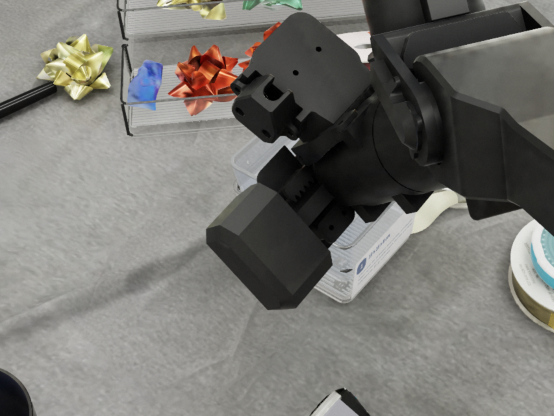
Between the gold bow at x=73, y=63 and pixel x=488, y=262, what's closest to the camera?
pixel x=488, y=262
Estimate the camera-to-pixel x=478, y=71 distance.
0.447 meters
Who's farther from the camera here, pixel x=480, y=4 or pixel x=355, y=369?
pixel x=355, y=369
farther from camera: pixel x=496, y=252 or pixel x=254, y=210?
pixel x=496, y=252
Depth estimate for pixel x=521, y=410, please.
0.713 meters
